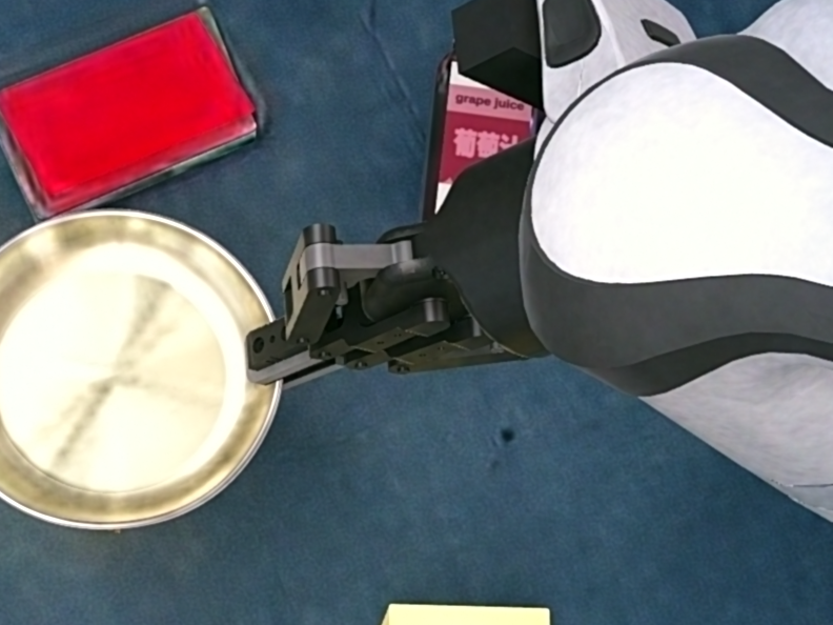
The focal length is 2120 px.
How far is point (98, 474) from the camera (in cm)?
83.8
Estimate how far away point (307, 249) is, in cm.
75.1
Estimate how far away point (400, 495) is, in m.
1.004
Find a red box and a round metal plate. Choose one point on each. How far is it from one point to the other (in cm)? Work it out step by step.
Red box: pixel (110, 118), depth ~ 104.6 cm
Round metal plate: pixel (42, 368), depth ~ 85.2 cm
Offset across the image ~ 12.4 cm
Depth offset = 104.6 - 85.2 = 19.4 cm
Distance = sqrt(offset across the image**2 + depth offset**2) = sqrt(12.4**2 + 19.4**2) = 23.0 cm
